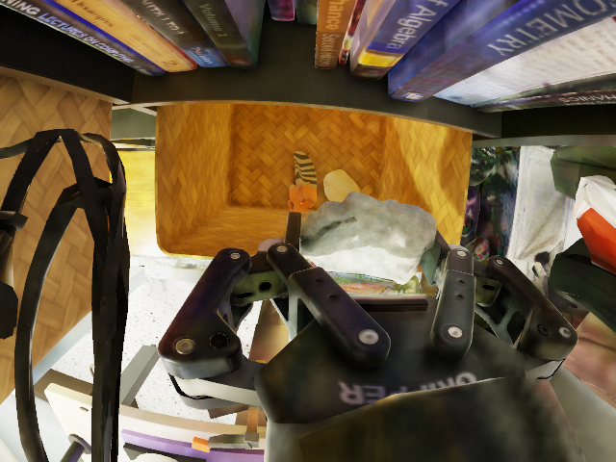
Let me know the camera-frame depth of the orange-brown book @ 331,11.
0.11 meters
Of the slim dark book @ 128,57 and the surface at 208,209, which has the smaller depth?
The slim dark book @ 128,57
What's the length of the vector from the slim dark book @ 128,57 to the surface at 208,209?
0.29 meters
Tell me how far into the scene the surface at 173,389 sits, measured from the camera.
1.54 meters
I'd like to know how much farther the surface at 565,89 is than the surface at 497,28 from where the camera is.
0.04 meters
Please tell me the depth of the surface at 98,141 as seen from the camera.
0.06 meters
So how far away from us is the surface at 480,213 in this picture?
1.36 meters
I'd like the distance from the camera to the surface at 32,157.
0.04 meters
